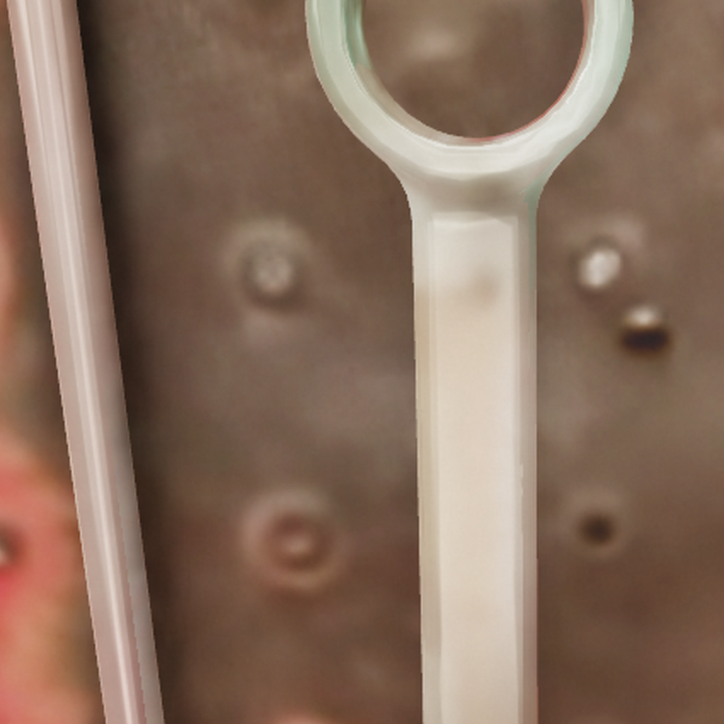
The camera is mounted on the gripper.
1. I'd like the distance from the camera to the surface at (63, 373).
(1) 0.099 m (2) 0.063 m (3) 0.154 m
(3) 0.154 m
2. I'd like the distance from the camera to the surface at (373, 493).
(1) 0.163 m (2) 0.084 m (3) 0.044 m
(1) 0.163 m
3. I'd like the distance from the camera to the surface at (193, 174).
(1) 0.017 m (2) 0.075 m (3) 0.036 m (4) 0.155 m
(4) 0.155 m
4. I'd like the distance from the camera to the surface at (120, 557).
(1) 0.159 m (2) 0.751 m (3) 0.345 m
(1) 0.159 m
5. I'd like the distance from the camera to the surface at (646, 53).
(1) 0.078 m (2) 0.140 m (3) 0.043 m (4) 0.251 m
(2) 0.140 m
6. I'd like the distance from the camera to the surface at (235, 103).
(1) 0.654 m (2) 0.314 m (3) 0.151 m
(3) 0.151 m
